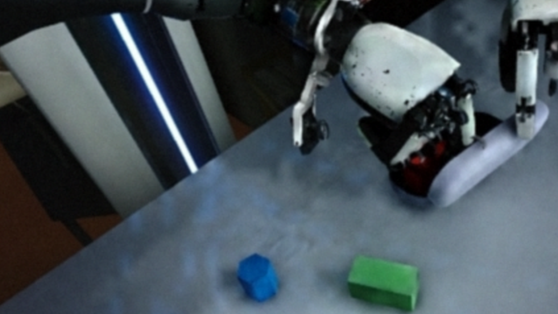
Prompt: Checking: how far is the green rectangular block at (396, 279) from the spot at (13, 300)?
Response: 40.6 cm

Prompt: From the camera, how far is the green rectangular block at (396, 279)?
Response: 38.1 cm

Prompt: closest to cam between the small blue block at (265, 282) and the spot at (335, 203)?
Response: the small blue block at (265, 282)

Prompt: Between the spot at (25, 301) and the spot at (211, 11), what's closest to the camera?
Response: the spot at (211, 11)

